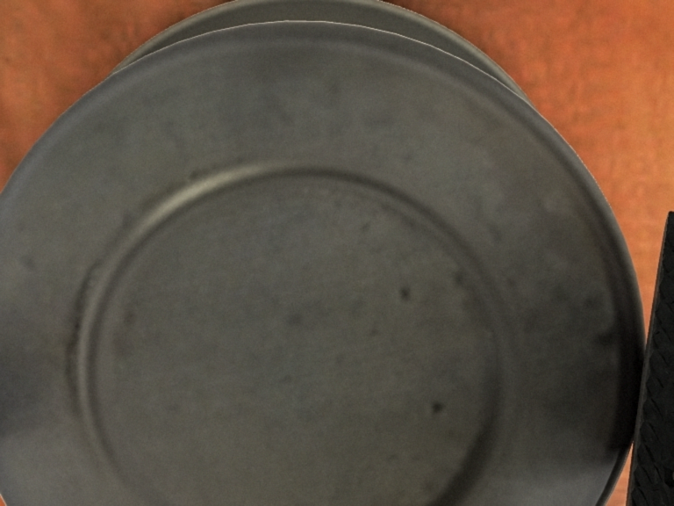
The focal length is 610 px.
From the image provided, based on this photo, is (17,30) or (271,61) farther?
(17,30)

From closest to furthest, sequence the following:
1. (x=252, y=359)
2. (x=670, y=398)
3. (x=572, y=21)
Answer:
1. (x=670, y=398)
2. (x=252, y=359)
3. (x=572, y=21)

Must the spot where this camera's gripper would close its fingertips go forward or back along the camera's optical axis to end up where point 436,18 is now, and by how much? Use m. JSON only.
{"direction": "forward", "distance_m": 0.044}

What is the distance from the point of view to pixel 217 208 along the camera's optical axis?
0.279 ft

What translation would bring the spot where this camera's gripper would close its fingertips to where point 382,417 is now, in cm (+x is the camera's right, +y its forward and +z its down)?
(1.2, -0.8, 0.8)

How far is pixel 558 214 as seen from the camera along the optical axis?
0.084 meters

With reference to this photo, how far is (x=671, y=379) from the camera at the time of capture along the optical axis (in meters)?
0.069

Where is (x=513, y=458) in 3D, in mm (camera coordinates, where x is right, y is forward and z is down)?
(26, 91, 30)

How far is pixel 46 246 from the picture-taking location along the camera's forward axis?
0.086 meters

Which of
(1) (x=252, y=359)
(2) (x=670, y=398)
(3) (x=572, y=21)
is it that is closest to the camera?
(2) (x=670, y=398)

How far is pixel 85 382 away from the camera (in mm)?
89

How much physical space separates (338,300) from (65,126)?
0.044m

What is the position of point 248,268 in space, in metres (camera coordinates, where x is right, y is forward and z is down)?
(-0.012, 0.087, 0.002)

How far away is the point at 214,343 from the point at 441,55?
0.051 meters

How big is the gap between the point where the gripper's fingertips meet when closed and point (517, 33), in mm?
93

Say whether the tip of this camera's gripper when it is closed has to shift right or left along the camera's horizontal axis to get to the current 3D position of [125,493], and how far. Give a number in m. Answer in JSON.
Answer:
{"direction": "left", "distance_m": 0.027}

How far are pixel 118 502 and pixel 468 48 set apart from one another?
4.55 inches

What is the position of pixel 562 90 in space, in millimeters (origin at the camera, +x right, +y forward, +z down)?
(53, 145, -38)

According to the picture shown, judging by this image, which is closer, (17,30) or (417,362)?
(417,362)

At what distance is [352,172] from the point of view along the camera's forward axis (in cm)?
8.3

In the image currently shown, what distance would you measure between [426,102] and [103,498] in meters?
0.075

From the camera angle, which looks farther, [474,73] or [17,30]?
[17,30]

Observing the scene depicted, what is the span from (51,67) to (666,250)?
0.136m

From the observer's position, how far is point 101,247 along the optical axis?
0.086 metres

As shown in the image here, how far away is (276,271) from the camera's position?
0.087 m

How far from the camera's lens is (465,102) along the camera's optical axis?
8.2cm

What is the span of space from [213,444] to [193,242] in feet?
0.101
